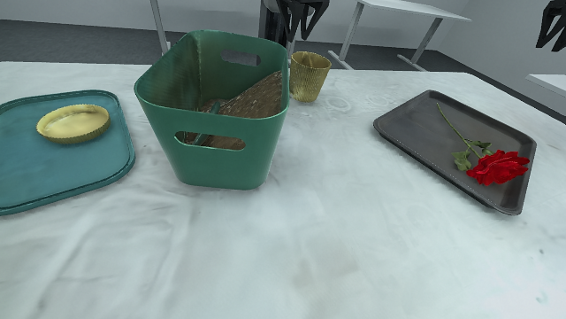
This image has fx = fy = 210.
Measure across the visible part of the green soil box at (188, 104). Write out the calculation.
Real size ≈ 16.2 cm
Edges: (136, 96), (284, 121)
Size in pixels = √((284 - 136)² + (121 - 96)²) = 150 px
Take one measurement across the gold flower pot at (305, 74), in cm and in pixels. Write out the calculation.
Real size ≈ 12.8 cm
Edges: (307, 102), (312, 52)
Size in pixels = √((312 - 307)² + (102 - 52)²) = 50 px
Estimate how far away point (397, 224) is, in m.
0.324
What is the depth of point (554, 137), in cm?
63.6
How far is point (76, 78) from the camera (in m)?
0.445
